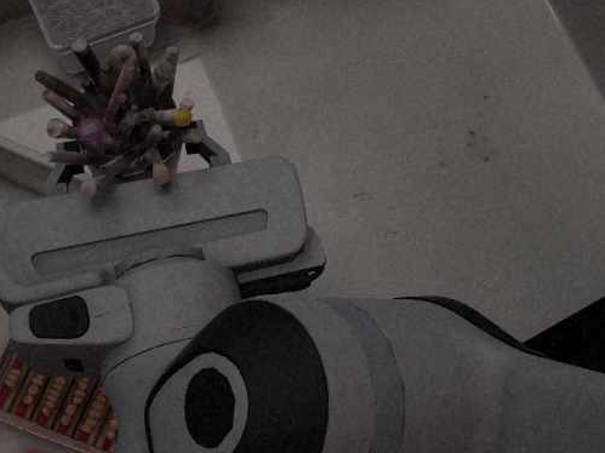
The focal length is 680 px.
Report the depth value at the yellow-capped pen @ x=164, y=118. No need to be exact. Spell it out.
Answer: Forty-three centimetres.
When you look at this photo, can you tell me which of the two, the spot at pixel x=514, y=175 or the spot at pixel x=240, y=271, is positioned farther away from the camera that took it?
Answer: The spot at pixel x=514, y=175.
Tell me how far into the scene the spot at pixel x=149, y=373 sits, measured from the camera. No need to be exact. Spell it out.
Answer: Thirty-five centimetres.
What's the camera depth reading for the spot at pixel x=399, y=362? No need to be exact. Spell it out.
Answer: Thirty centimetres.
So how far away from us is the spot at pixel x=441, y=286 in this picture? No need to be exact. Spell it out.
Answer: Seventy-two centimetres.
